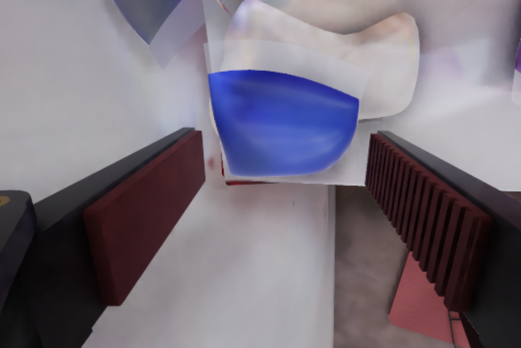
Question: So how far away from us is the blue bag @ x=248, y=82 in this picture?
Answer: 10.3 centimetres

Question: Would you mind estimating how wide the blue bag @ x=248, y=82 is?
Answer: 5.3 centimetres

